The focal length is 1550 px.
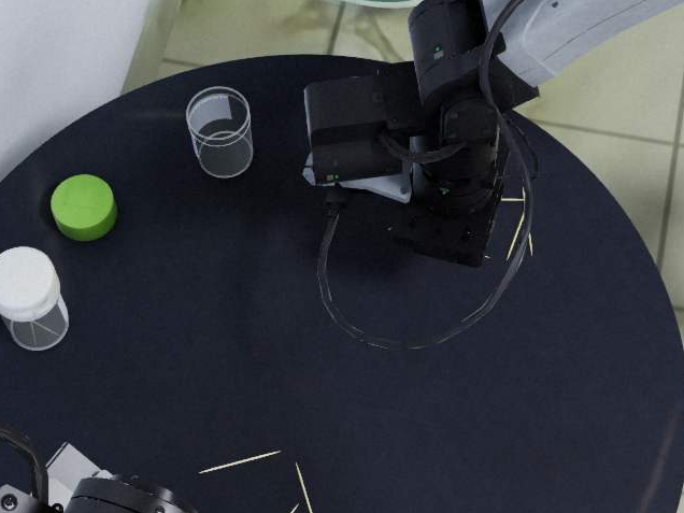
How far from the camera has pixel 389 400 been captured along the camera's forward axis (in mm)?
1162

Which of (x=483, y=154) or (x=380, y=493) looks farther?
(x=380, y=493)

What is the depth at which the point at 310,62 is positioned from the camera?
1.307 meters

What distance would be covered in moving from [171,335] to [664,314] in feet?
1.244

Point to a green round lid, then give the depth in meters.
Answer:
(87, 199), 1.225 meters

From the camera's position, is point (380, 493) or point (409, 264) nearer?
point (380, 493)

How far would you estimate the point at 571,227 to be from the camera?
4.021ft

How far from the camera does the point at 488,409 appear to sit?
3.792 feet

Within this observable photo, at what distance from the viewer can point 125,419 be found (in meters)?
1.162

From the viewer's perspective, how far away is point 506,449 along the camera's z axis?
3.743 ft

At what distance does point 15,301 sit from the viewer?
3.672ft

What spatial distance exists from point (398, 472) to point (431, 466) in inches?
0.99

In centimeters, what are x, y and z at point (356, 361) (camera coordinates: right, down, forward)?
(1.1, 8.0, 117.7)

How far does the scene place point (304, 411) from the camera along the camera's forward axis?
1.160 metres

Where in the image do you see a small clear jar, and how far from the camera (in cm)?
(46, 325), 115.9 cm

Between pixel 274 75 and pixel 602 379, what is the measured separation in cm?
37.7

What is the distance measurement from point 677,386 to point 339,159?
13.32 inches

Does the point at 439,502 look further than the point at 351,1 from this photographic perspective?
No

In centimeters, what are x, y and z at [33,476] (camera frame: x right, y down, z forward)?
(-13.2, 9.4, 66.4)

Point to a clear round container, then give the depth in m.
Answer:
(211, 123), 1.261 m
